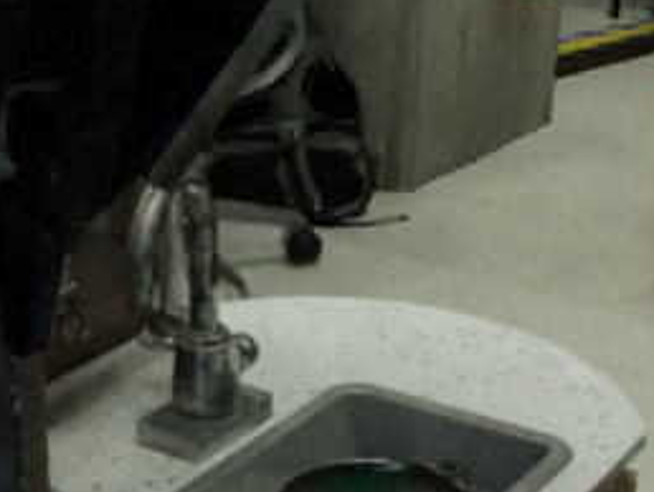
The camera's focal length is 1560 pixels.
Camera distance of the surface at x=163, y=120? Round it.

Roughly 33 centimeters.

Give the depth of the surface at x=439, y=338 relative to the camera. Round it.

Roughly 121 centimeters.

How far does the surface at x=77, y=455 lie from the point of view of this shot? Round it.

Roughly 101 centimeters.

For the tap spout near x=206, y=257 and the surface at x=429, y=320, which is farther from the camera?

The surface at x=429, y=320.

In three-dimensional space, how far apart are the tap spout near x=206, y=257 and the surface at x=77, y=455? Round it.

Roughly 16 centimeters.

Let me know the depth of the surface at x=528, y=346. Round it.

Roughly 121 centimeters.

